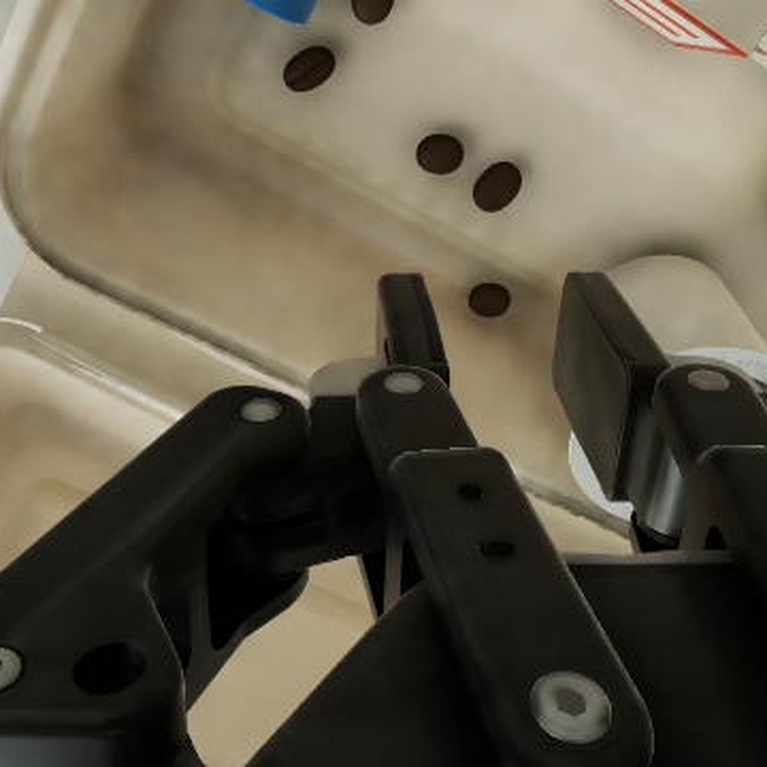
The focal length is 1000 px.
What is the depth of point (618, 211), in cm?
23.1
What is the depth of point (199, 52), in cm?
21.5
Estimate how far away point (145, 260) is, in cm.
20.7
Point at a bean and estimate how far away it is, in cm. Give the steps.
Position in the image: (508, 177)
Edge pixels: (477, 206), (517, 166)
Span in the image = √((517 − 477)² + (206 − 166)²) = 57 px
Real span ≈ 1.2 cm
Depth = focal length × real span ÷ span in the image = 1000 × 1.2 ÷ 57 = 21.1 cm
